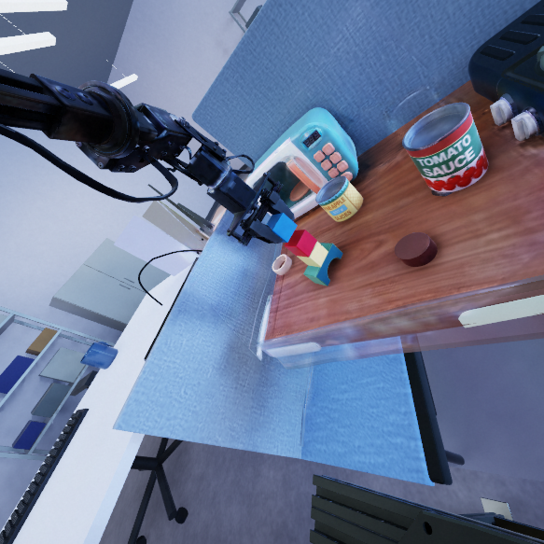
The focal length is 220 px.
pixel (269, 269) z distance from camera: 26.3 inches
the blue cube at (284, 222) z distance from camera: 11.5 inches
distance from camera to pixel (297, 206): 19.7 inches
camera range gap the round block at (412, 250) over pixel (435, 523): 3.8 inches
